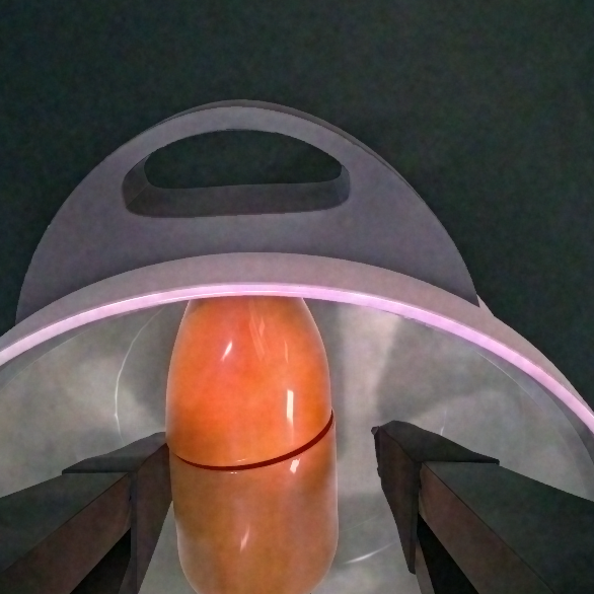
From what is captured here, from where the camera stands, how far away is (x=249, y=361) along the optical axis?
0.329 ft

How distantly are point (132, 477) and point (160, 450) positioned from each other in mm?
14

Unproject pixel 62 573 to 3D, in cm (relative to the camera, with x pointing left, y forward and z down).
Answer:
(3.2, 8.0, 3.7)

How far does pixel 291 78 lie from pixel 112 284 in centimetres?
6.0

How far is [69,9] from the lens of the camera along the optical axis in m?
0.11

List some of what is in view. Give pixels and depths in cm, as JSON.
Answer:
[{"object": "toy carrot", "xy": [240, 369], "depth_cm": 10.0}]

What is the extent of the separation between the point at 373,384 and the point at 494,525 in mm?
62

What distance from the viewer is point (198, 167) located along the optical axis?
0.12 metres

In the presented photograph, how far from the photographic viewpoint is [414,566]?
111mm

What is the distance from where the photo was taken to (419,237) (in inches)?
2.91

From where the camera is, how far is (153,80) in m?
0.11

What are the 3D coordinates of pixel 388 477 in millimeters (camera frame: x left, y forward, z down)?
(-19, 122, 37)

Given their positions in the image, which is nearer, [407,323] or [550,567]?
[550,567]

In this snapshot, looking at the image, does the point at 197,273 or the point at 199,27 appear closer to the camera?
the point at 197,273

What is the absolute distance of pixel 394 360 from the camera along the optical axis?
5.22 inches

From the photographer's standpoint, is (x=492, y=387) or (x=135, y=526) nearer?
(x=135, y=526)

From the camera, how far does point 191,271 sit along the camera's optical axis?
0.07 meters

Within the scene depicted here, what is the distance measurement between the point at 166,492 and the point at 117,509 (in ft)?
0.08
